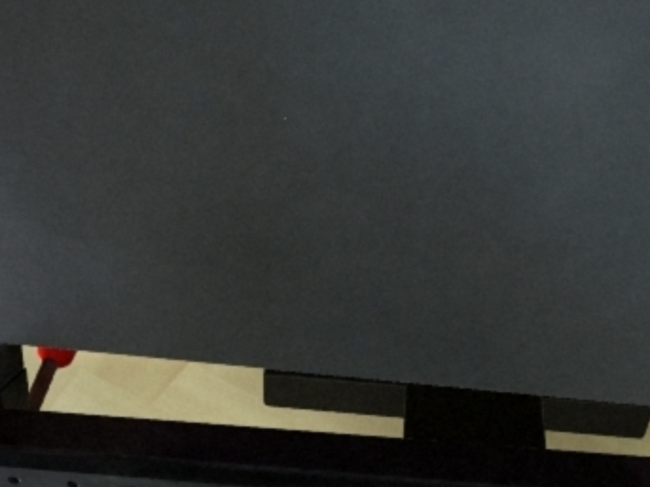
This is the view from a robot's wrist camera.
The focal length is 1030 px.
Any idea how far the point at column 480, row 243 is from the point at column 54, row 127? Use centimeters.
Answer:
16.3
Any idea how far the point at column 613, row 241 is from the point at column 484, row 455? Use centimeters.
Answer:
15.7
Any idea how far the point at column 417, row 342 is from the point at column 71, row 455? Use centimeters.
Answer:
19.2
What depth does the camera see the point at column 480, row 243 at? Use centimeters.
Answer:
39.1
